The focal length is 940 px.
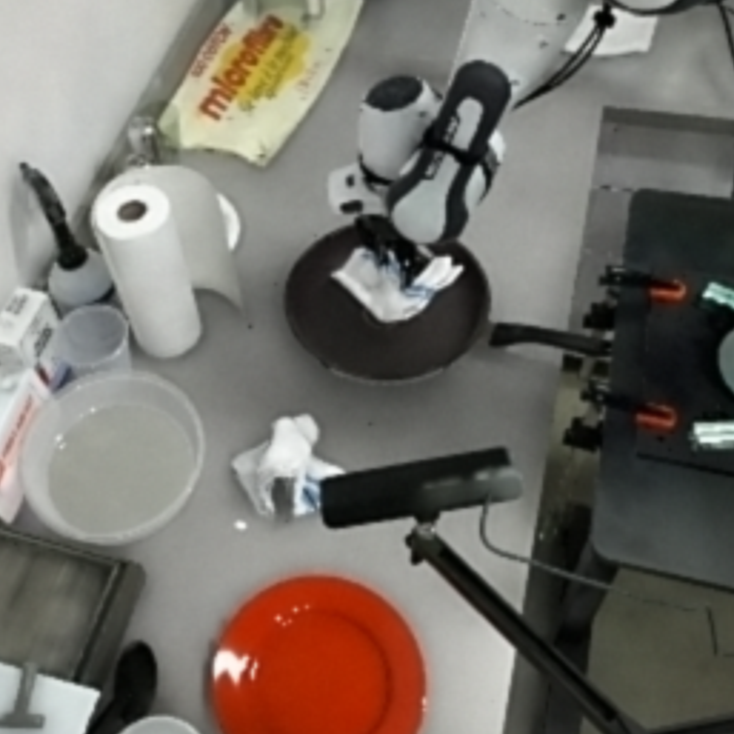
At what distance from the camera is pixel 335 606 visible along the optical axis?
1.22 meters

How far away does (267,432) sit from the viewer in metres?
1.39

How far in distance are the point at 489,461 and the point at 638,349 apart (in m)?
0.53

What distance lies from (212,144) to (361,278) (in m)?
0.49

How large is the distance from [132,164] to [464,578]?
0.83 metres

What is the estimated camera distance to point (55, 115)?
1.39m

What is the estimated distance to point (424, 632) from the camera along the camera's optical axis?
1228 mm

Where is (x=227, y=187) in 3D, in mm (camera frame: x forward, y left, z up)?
(1675, 259, 328)

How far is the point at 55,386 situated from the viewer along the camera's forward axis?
4.656 feet

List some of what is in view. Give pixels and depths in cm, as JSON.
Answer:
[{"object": "printed tea towel", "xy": [232, 95], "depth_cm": 180.7}, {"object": "grey tray", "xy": [1, 584], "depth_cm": 120.4}, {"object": "red plate", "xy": [341, 706], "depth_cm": 115.9}, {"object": "white paper towel roll", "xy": [138, 209], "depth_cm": 129.1}]

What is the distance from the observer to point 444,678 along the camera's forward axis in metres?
1.20

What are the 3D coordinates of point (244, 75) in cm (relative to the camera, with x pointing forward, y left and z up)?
(183.9, 25.0, 58.3)

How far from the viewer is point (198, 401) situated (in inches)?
55.94

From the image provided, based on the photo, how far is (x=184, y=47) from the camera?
5.856 feet
